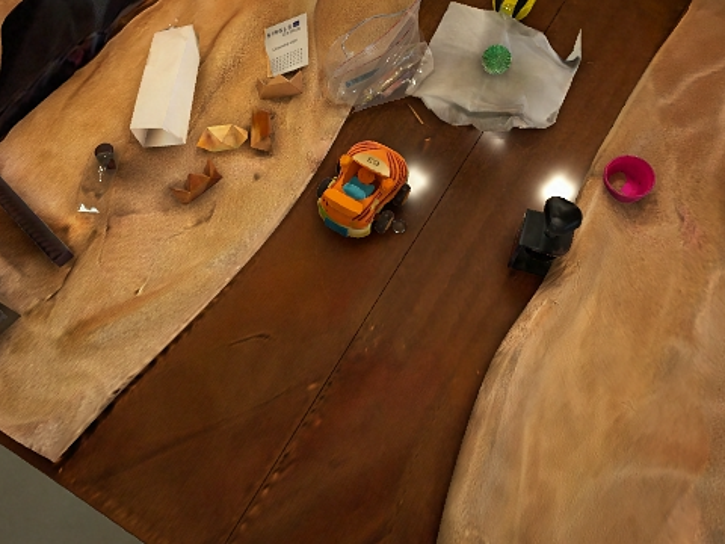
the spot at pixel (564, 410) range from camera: 75.1cm.
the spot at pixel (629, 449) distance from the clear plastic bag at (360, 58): 54.9cm.
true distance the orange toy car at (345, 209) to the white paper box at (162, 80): 28.4cm.
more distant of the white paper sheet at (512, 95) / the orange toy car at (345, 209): The white paper sheet.
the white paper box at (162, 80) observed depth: 83.4cm.
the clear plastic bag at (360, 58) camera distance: 83.9cm.
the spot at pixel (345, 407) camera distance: 76.1cm.
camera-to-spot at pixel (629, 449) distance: 73.7cm.
